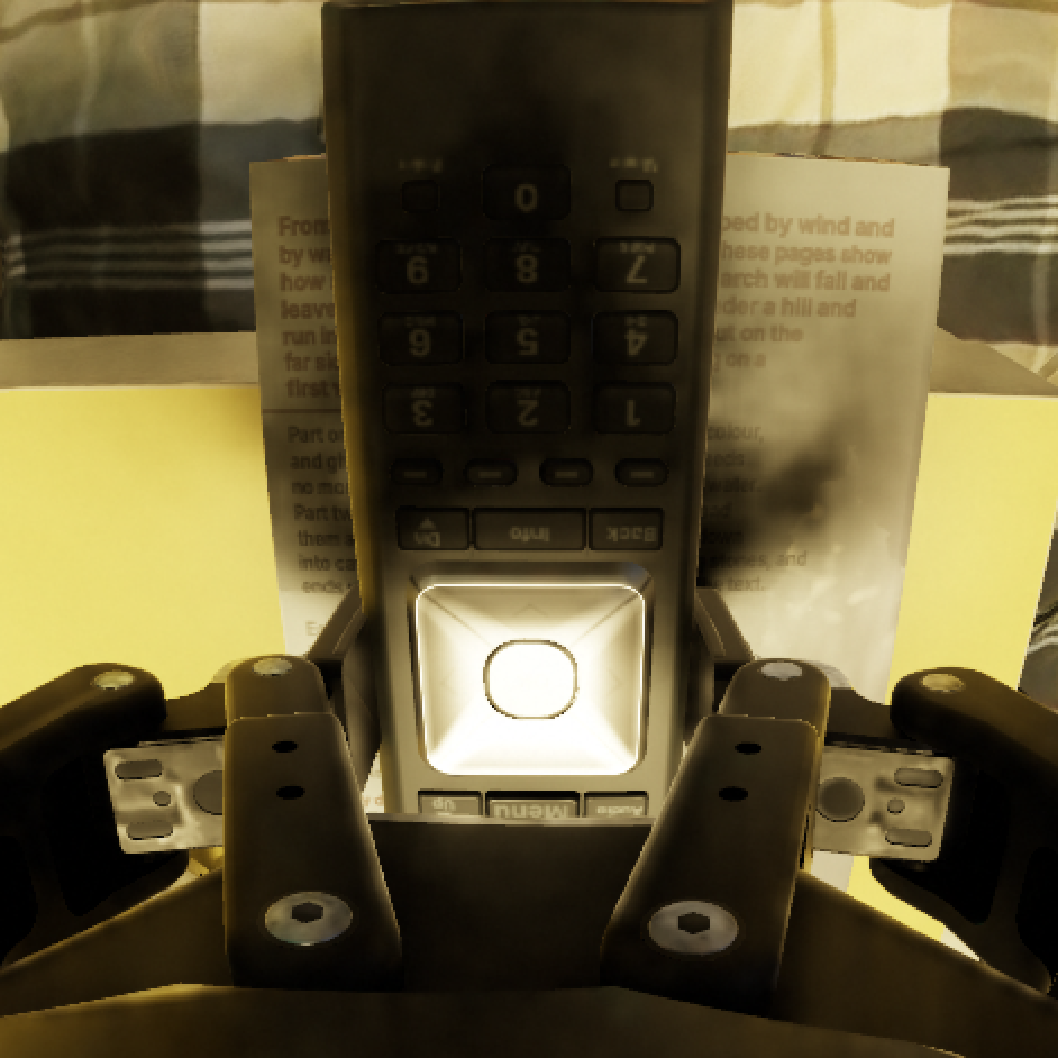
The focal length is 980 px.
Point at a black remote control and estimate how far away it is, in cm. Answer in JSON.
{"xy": [598, 176], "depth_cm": 11.6}
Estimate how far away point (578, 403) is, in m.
0.13
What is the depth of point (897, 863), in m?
0.11
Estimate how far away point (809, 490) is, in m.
0.15
